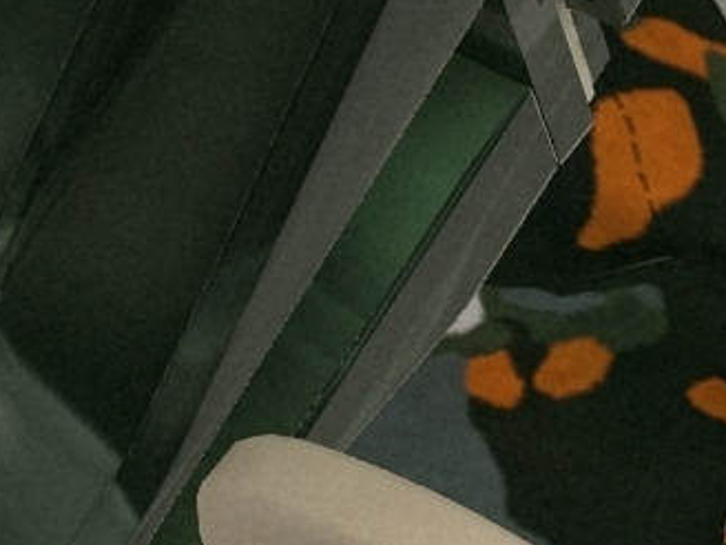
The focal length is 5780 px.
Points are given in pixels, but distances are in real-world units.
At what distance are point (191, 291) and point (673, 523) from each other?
0.282m

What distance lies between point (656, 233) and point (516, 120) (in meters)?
0.249

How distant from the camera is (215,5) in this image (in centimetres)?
50.7

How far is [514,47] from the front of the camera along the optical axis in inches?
20.49

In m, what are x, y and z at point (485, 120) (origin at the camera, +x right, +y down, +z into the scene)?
(0.011, -0.014, 0.526)

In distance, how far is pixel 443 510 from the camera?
38.2cm

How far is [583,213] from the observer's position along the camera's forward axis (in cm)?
78.1

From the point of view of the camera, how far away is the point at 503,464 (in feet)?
2.559

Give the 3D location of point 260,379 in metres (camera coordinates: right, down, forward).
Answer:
(-0.009, 0.010, 0.517)

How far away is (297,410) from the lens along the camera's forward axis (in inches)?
20.27

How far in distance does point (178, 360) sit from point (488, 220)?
0.170 ft

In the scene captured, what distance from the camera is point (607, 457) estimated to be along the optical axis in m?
0.778

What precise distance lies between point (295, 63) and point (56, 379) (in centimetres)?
3.5

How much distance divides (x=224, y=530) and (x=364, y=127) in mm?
91

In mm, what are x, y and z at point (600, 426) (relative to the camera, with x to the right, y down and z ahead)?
(32, 21, 781)

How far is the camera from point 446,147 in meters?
0.525

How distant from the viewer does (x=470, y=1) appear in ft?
1.650
